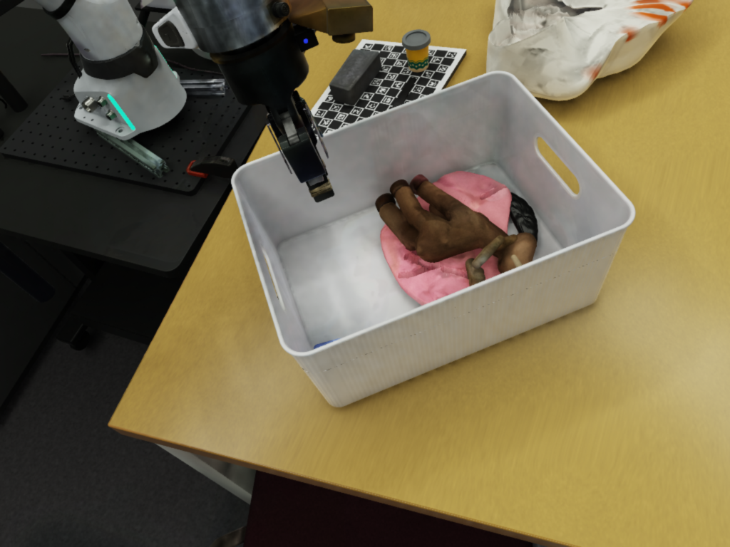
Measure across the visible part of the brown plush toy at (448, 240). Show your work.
Physical size ≈ 8.1 cm
Edge pixels: (437, 262), (467, 206)
Size in the image = sqrt((467 - 437)^2 + (262 - 206)^2) = 64 px
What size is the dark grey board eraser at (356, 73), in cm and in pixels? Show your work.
Physical size ≈ 11.3 cm
Edge pixels: (337, 101), (372, 51)
Size in the image = sqrt((372 - 337)^2 + (101 - 51)^2) = 61 px
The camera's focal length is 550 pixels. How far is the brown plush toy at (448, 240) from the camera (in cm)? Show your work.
Depth = focal length * physical size / size in the image = 550 * 8.1 / 64 = 69.6 cm
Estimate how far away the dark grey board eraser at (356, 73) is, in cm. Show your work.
Depth = focal length * physical size / size in the image = 550 * 11.3 / 61 = 101.9 cm
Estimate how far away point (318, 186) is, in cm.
57.1
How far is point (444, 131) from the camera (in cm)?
75.2
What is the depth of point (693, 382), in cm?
60.2
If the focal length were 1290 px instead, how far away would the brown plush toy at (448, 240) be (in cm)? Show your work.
Depth = focal length * physical size / size in the image = 1290 * 8.1 / 64 = 163.3 cm
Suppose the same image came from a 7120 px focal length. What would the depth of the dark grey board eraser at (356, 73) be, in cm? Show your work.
Depth = focal length * physical size / size in the image = 7120 * 11.3 / 61 = 1319.0 cm
